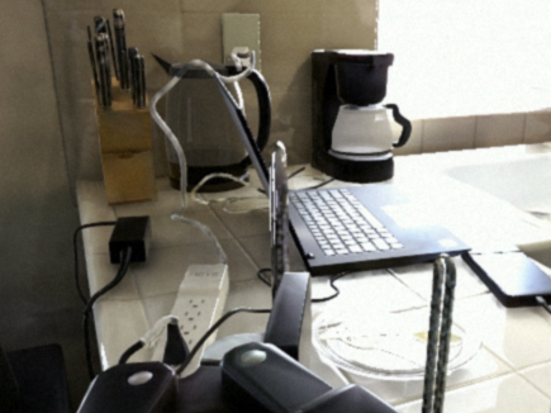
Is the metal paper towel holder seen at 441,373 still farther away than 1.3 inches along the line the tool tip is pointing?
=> Yes.
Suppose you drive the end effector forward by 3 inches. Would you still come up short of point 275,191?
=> No.
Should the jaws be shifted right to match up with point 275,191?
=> No.
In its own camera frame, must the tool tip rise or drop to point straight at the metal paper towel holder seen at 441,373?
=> Down.
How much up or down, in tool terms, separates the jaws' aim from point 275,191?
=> Up by 0.6 inches.
